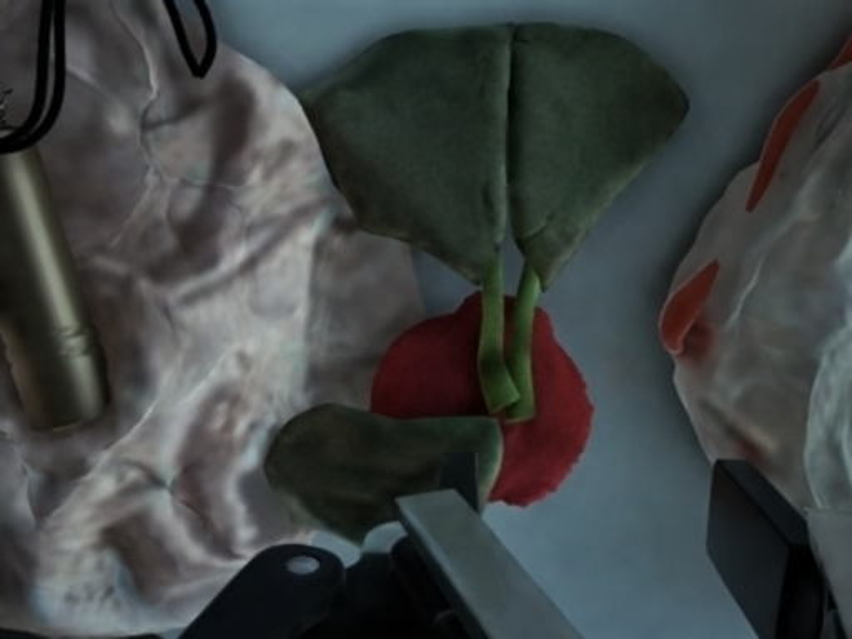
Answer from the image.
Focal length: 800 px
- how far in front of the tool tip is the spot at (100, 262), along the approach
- Roughly 8.6 cm.
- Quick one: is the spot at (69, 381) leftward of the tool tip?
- yes
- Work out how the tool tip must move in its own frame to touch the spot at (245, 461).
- Move the gripper 9.7 cm to the left, 3.1 cm down and 8.6 cm forward.
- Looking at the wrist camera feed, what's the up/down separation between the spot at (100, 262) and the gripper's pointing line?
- Jog 3.4 cm up.
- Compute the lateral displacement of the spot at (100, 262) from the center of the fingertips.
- 13.9 cm to the left, more or less.
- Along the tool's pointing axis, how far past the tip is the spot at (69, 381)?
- 6.6 cm in the pointing direction.
